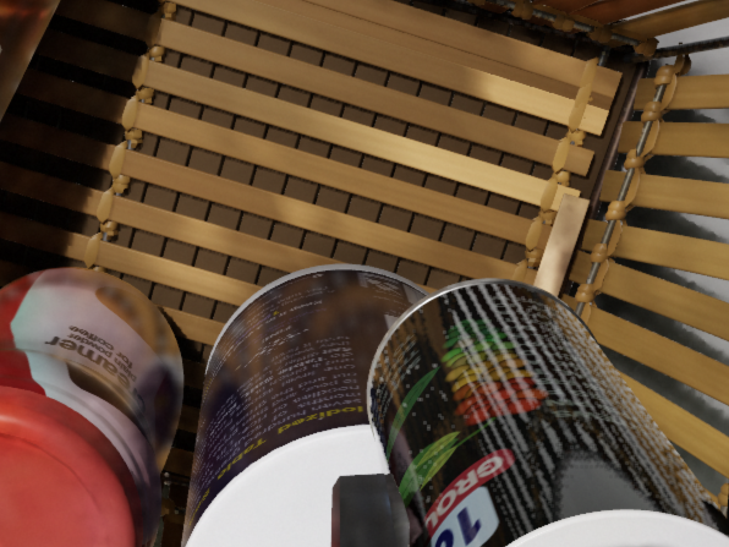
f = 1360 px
Query: What's the depth to the spot at (103, 318)? Round it.
Result: 36 centimeters
Query: Need depth of the spot at (75, 42) from the camera. Round it.
Result: 39 centimeters
Query: Tell me the distance from the viewpoint to the red lidded container at (51, 344). Round it.
Result: 33 centimeters
Query: the depth at the spot at (5, 55)? Round it.
Result: 34 centimeters
Query: Estimate how far from the lens the spot at (256, 181) is. Round it.
Result: 40 centimeters
Query: Range to the spot at (389, 408)? Round it.
Result: 20 centimeters
